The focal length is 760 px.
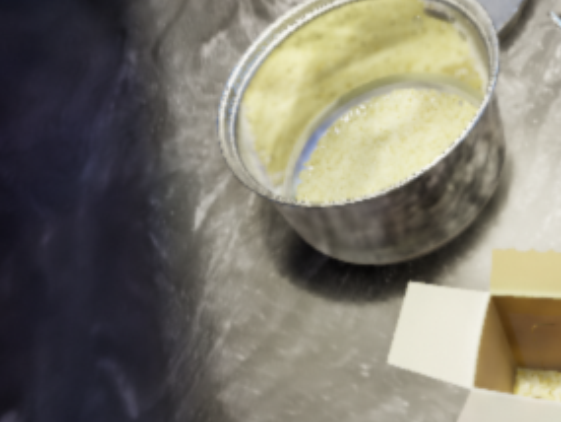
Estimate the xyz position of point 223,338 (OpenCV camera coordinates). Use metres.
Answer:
(-0.038, 0.088, 0.517)

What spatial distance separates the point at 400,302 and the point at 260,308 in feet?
0.328

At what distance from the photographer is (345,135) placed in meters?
0.559

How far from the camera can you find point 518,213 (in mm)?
474

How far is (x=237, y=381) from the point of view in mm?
493

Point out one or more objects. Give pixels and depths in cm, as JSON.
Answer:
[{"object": "open carton box", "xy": [538, 332], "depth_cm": 33.1}, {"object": "silver saucepan", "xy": [349, 64], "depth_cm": 54.9}]

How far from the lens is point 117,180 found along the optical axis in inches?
25.62

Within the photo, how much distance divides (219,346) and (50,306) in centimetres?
16.3

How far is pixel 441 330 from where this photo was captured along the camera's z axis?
1.014ft

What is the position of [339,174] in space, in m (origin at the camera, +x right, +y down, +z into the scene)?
(0.043, -0.025, 0.540)

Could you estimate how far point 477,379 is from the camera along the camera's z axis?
303 mm

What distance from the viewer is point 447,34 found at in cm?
49.8

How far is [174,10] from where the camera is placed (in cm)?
75.0
